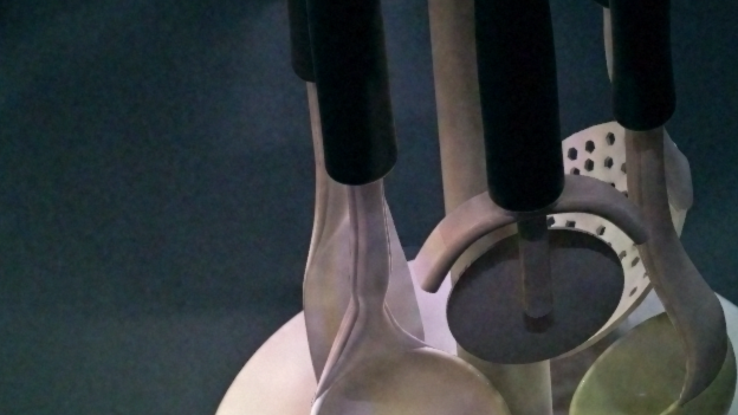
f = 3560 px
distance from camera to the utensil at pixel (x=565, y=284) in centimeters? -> 71.3
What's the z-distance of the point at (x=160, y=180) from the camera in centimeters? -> 89.3
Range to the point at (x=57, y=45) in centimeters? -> 93.5
